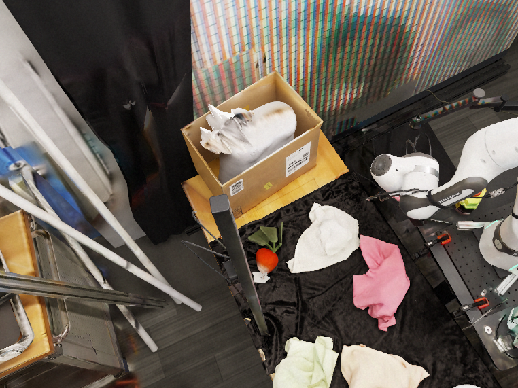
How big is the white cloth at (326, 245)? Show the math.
True span: about 23.2 cm
Edge pixels: (315, 270), (342, 211)
Span in the image = sqrt((342 - 315)^2 + (270 - 211)^2) = 65 px
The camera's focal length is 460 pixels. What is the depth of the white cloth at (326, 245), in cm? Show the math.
Depth = focal length * true span / span in the image = 460 * 23.2 / 65 = 164.2 cm
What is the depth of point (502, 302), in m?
1.458
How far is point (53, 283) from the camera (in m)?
1.455
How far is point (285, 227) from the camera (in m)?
1.655
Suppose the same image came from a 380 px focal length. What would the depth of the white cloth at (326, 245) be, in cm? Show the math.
Depth = focal length * true span / span in the image = 380 * 23.2 / 65 = 135.6 cm
